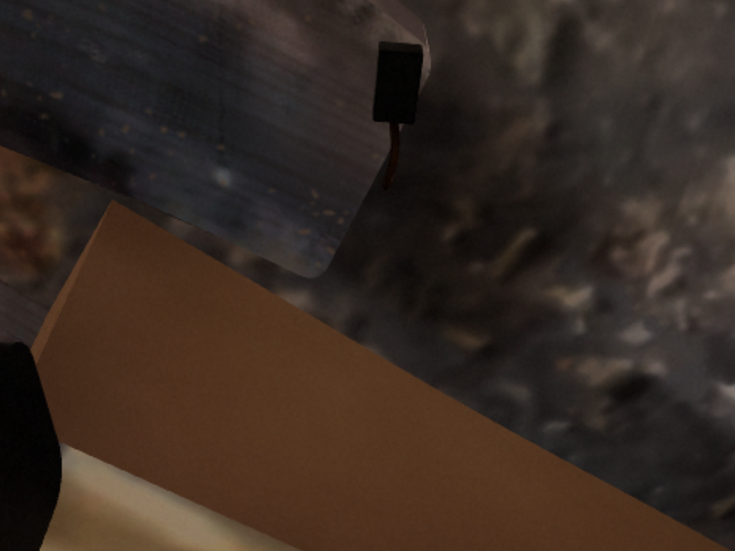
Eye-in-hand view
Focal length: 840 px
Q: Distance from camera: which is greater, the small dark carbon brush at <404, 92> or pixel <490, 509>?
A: pixel <490, 509>
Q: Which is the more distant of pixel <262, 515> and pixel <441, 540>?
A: pixel <441, 540>
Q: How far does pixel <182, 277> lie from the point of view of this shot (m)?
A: 0.183
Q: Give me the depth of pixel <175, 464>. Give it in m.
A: 0.144
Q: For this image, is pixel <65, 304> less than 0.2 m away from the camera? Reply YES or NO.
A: YES
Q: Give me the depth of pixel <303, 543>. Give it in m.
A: 0.149
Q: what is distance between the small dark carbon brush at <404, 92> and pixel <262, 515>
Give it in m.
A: 0.081
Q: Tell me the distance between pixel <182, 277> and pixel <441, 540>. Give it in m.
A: 0.079
